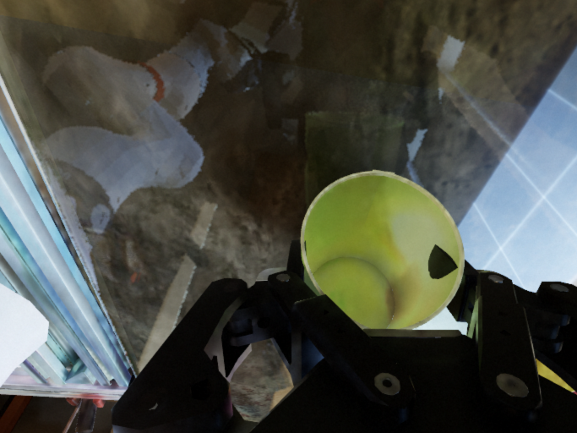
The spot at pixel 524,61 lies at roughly 135 mm from the camera.
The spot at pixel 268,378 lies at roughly 366 mm from the camera.
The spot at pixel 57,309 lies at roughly 319 mm from the camera.
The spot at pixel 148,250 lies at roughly 231 mm from the camera.
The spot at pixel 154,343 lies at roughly 323 mm from the camera.
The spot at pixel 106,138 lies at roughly 173 mm from the camera.
